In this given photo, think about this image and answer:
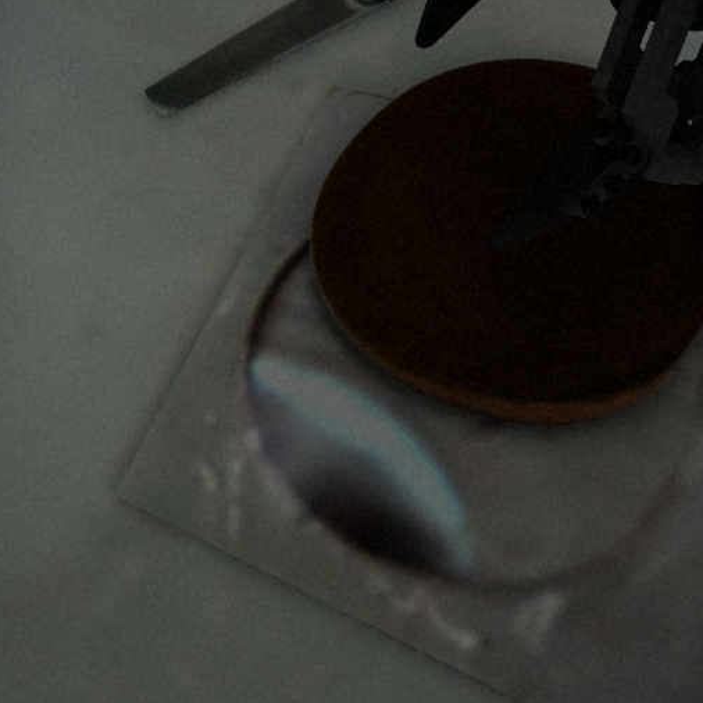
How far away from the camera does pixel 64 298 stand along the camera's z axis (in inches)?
16.09

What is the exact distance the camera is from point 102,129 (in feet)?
1.457

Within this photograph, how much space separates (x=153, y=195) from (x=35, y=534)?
0.158 meters

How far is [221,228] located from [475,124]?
0.120 meters

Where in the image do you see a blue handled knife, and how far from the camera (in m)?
[298, 28], 0.449 m

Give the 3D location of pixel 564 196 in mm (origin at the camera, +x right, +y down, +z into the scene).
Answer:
(57, -42, 255)

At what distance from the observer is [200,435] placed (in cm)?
37.2

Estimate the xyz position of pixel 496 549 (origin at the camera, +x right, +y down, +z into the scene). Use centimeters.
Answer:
(4.9, 6.7, 34.1)

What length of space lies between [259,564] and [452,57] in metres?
0.244

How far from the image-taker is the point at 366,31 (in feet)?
1.459

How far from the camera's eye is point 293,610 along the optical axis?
0.345m

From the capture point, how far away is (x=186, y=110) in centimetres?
44.1

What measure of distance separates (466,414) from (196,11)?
0.258 meters

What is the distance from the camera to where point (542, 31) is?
43.0cm

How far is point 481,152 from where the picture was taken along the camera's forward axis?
0.382 metres
